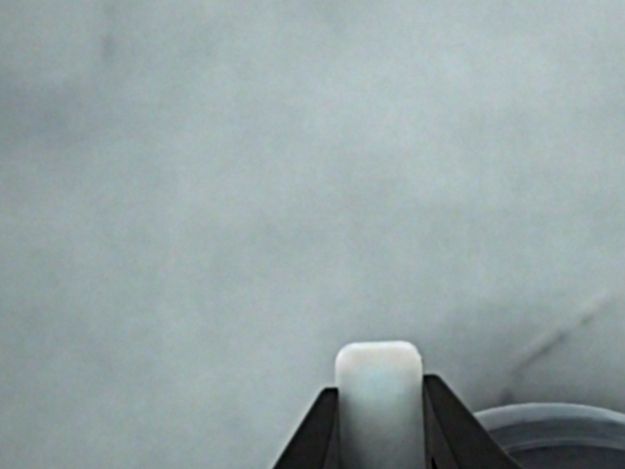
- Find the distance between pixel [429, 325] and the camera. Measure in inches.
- That's 6.9 in.
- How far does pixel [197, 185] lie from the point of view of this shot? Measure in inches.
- Approximately 7.1 in.
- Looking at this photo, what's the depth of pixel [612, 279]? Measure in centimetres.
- Estimated at 16.9 cm.
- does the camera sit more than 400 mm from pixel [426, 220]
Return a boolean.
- False
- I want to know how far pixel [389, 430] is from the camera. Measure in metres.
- It's about 0.110 m away.
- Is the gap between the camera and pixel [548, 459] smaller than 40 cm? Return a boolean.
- True
